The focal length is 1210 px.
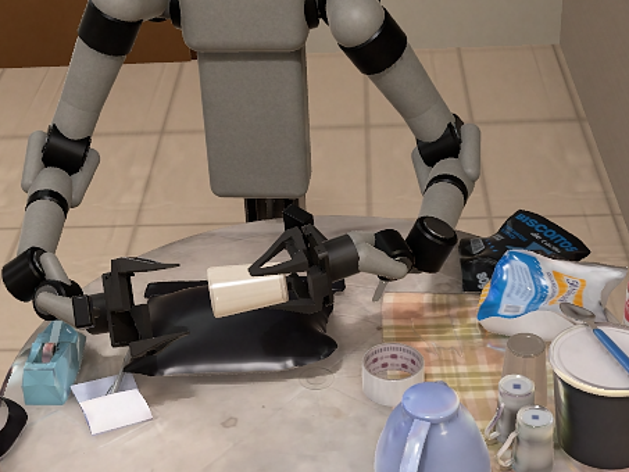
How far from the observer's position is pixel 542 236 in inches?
78.34

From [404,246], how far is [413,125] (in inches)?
11.72

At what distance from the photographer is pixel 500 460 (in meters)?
1.588

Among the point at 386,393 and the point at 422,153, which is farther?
the point at 422,153

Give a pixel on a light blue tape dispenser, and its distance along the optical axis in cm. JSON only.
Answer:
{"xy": [56, 389], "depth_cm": 172.7}

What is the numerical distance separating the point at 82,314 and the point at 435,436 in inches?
18.65

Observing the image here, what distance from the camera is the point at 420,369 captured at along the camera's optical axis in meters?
1.710

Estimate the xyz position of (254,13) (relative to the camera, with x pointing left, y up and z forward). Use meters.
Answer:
(0.091, 0.339, 1.840)

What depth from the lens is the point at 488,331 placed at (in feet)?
6.056

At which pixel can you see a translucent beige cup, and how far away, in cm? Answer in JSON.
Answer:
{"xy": [224, 282], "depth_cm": 159.0}

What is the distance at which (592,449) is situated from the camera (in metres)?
1.581

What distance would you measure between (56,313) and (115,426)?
0.186 metres

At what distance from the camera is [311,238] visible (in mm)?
1620

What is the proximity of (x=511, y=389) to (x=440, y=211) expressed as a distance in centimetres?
27.5

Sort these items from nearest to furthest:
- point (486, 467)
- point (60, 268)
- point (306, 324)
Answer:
point (486, 467) < point (60, 268) < point (306, 324)

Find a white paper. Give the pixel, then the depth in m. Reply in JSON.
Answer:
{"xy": [118, 415], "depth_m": 1.693}

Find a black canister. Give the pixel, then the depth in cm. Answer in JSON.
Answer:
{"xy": [589, 431], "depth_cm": 156.5}

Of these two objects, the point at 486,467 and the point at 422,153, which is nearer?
the point at 486,467

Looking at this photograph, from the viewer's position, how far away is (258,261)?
1603mm

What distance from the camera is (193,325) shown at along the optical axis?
70.71 inches

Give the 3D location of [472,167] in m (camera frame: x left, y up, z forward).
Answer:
(-0.239, 0.104, 1.853)
